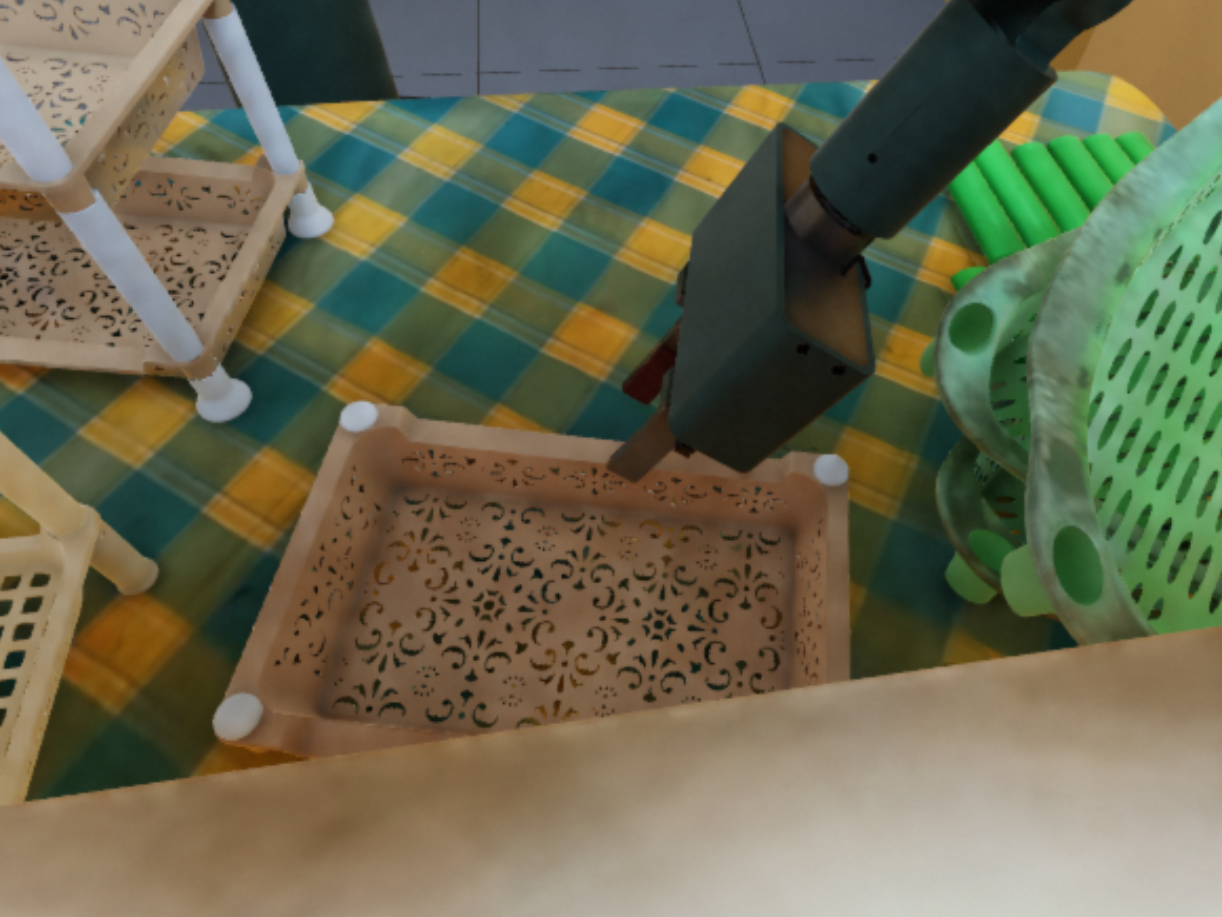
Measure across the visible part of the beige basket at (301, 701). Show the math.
Physical size ≈ 27.2 cm
Opposite edges: (275, 573), (849, 637)
Apparent size = √((849 - 275)² + (637 - 573)²) = 578 px
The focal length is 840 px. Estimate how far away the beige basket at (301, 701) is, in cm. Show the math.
Distance = focal length · physical size / apparent size = 840 · 27.2 / 578 = 39.5 cm
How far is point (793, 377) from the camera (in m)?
0.303
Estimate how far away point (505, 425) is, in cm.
51.0
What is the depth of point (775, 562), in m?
0.468
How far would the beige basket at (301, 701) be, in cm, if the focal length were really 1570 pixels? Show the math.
Distance = focal length · physical size / apparent size = 1570 · 27.2 / 578 = 73.9 cm
